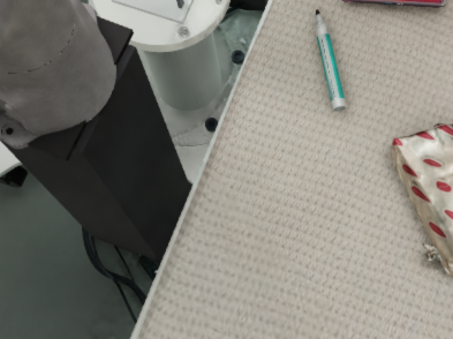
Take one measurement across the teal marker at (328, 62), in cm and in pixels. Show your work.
Actual span ~ 12.7 cm
Opposite edges: (316, 9), (340, 110)
Apparent span = sqrt((340 - 316)**2 + (110 - 9)**2) = 104 px
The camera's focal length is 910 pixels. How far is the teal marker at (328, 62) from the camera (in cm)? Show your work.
Depth = focal length * actual span / apparent span = 910 * 12.7 / 104 = 111.1 cm
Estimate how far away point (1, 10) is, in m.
0.70
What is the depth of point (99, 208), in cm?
133.3
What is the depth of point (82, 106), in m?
1.00
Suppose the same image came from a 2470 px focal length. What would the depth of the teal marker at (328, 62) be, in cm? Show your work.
Depth = focal length * actual span / apparent span = 2470 * 12.7 / 104 = 301.6 cm
